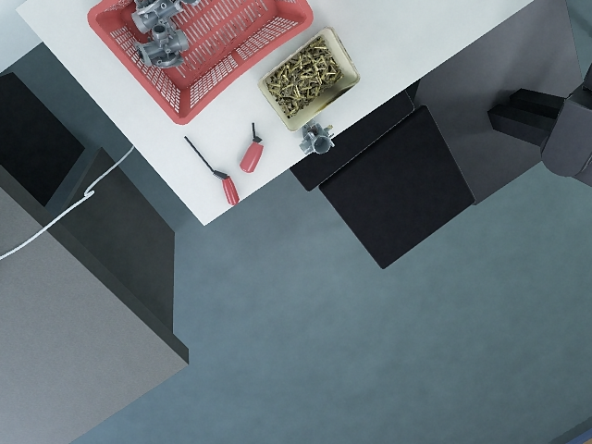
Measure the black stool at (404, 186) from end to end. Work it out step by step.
Real size ≈ 41.5 cm
Opposite edges: (349, 229), (450, 151)
Apparent size = √((450 − 349)² + (229 − 151)²) = 128 px
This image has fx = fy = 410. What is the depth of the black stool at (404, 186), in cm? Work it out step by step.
Distance from the camera = focal length × real size ÷ apparent size = 410 × 41.5 ÷ 128 = 132.9 cm
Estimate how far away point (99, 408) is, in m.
1.07
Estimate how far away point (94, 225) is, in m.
1.10
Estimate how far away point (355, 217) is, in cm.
138.2
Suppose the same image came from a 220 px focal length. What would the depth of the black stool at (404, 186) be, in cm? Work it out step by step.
Distance from the camera = focal length × real size ÷ apparent size = 220 × 41.5 ÷ 128 = 71.3 cm
